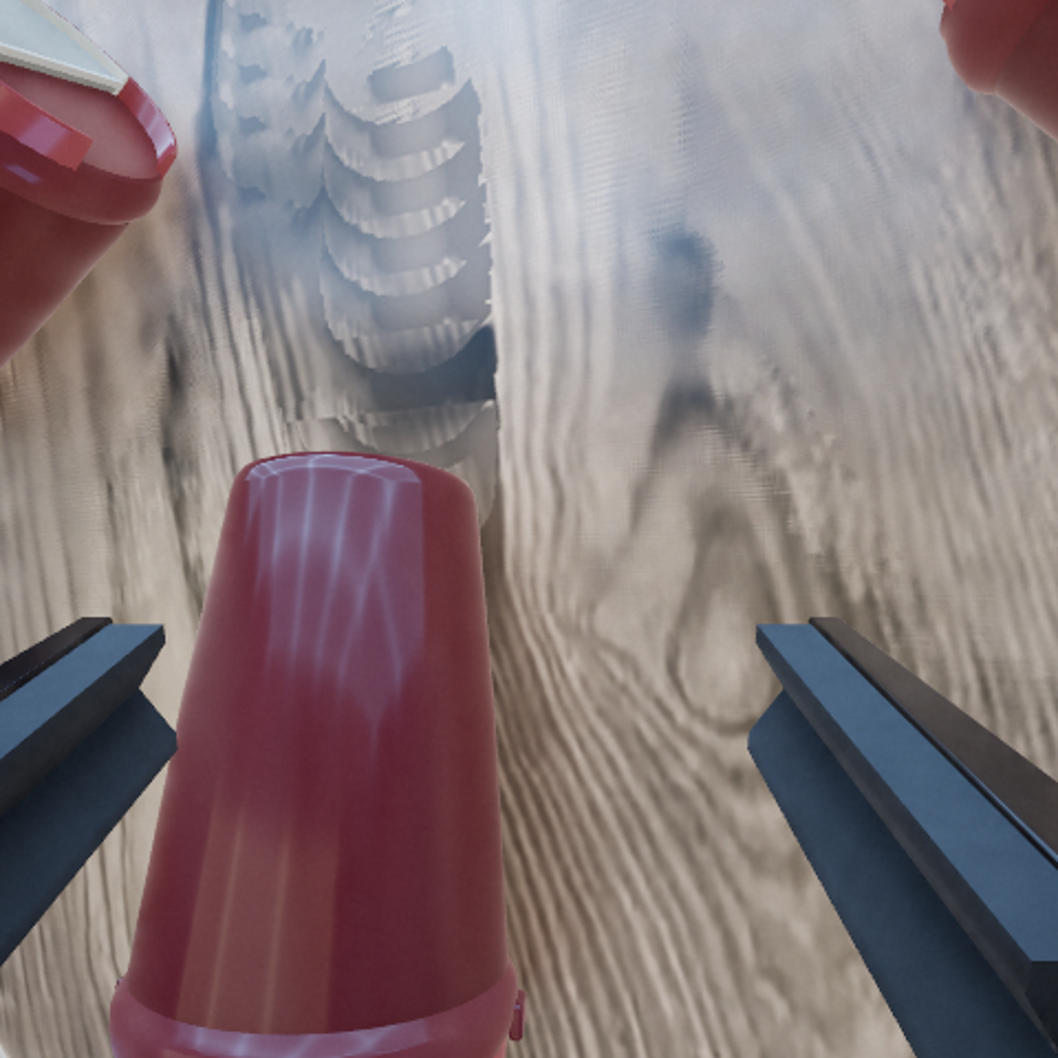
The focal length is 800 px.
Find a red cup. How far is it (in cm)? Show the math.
Location: (369, 616)
Edge pixels: (317, 452), (317, 1033)
Size in pixels = 1033 − 452 = 581 px
Physical size ≈ 11.2 cm
Depth = focal length × physical size ÷ size in pixels = 800 × 11.2 ÷ 581 = 15.4 cm
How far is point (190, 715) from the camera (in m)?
0.169
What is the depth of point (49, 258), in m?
0.241
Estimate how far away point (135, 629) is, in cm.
10.8
